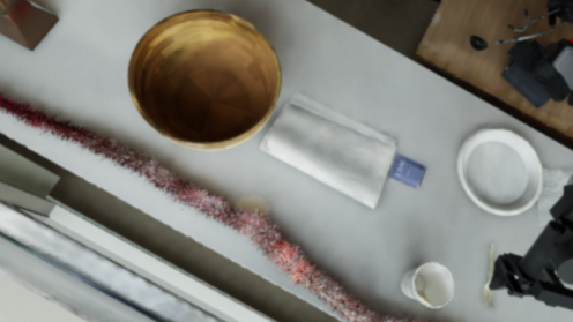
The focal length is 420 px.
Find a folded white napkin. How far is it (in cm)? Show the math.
Pixel: (364, 170)
Endpoints: (276, 120), (386, 175)
Span in pixels = √((386 - 276)² + (175 - 120)²) = 123 px
Real span ≈ 29.1 cm
Depth = focal length · real span / span in pixels = 420 · 29.1 / 123 = 99.4 cm
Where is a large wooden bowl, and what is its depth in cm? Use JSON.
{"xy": [214, 104], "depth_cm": 97.4}
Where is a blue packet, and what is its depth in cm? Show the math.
Pixel: (408, 169)
Endpoints: (392, 164), (422, 177)
Span in pixels = √((422 - 392)² + (177 - 164)²) = 33 px
Real span ≈ 7.7 cm
Depth = focal length · real span / span in pixels = 420 · 7.7 / 33 = 98.0 cm
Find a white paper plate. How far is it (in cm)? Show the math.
Pixel: (499, 156)
Endpoints: (467, 138), (533, 204)
Span in pixels = √((533 - 467)² + (204 - 138)²) = 93 px
Real span ≈ 22.3 cm
Depth = focal length · real span / span in pixels = 420 · 22.3 / 93 = 100.7 cm
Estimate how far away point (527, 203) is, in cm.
102.2
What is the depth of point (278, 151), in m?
0.945
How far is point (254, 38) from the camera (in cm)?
91.0
